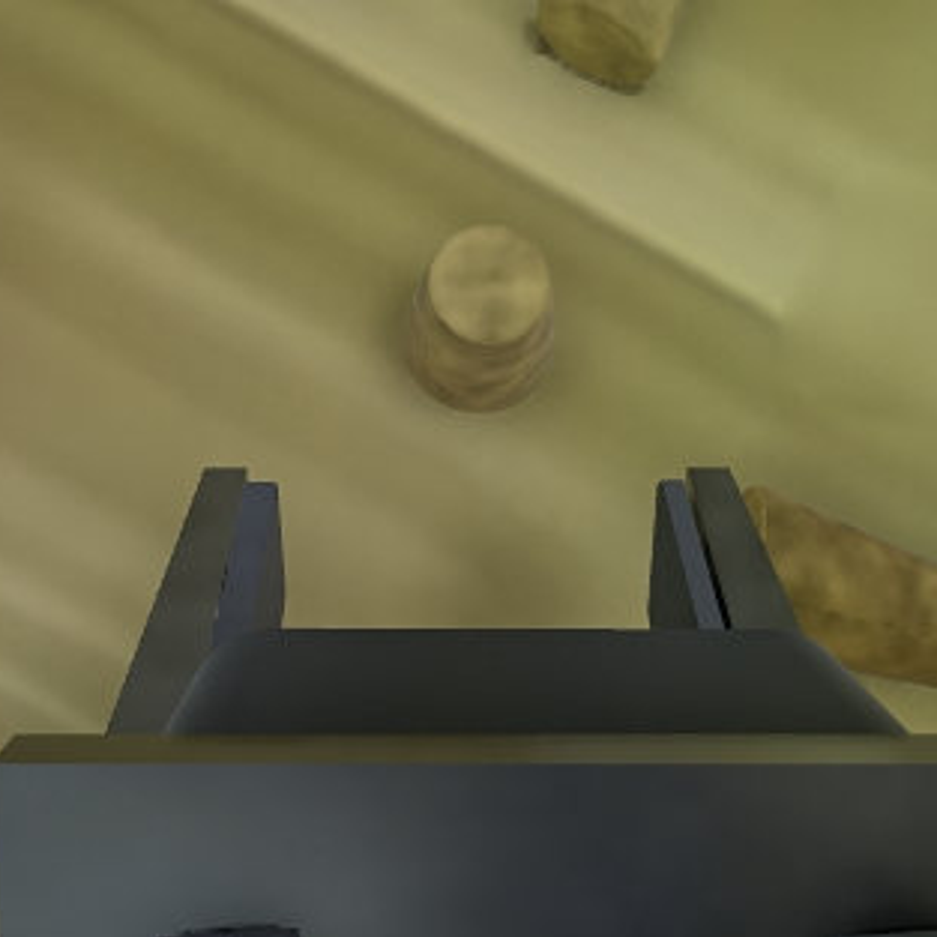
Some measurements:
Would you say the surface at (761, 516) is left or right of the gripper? From what I can see, right.
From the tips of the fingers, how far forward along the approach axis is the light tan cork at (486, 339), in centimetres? 4.0 cm from the fingertips.
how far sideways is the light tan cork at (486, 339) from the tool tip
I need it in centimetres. Just about 0.3 cm right.
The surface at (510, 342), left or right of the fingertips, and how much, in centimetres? It's 0.6 cm right.
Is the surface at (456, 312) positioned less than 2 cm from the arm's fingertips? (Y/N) N
